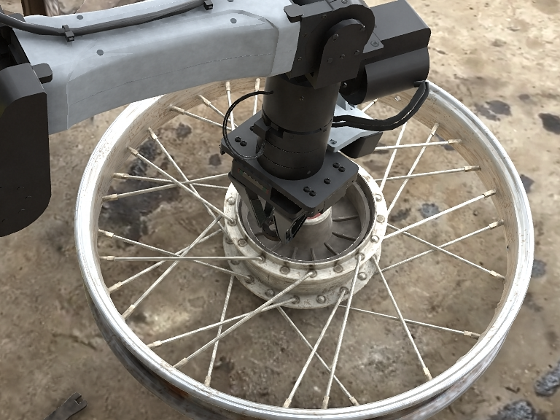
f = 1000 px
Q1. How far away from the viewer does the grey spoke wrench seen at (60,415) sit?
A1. The grey spoke wrench seen at (60,415) is at a depth of 890 millimeters.

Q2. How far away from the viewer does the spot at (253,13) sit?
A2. The spot at (253,13) is at a depth of 655 millimeters.

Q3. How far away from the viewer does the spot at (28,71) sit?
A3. The spot at (28,71) is at a depth of 588 millimeters.

